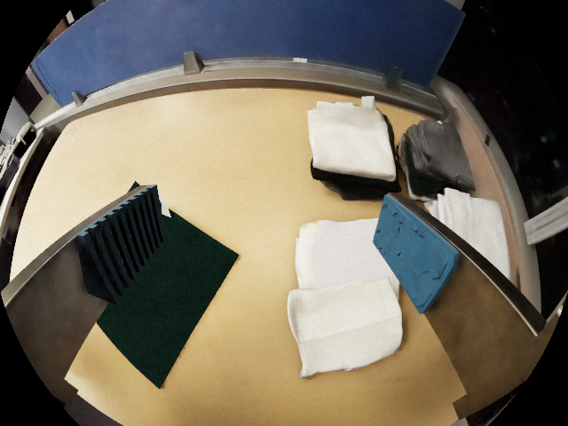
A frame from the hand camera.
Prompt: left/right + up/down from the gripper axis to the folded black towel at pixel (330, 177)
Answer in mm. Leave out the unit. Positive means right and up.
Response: (+93, -51)

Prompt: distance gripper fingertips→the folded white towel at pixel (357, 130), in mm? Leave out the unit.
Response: 337

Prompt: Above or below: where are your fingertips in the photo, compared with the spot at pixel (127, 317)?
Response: above

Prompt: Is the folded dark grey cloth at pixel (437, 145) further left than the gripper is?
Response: no

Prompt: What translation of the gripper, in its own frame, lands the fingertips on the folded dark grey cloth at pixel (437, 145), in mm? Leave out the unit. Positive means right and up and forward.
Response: (+336, +25, +273)

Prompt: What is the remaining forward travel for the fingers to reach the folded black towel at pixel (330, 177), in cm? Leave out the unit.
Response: 25.8

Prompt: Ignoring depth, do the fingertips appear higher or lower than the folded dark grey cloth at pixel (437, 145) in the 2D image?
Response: lower

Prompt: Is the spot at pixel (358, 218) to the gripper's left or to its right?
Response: right

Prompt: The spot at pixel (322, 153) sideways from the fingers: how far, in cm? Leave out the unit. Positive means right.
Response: +7.8

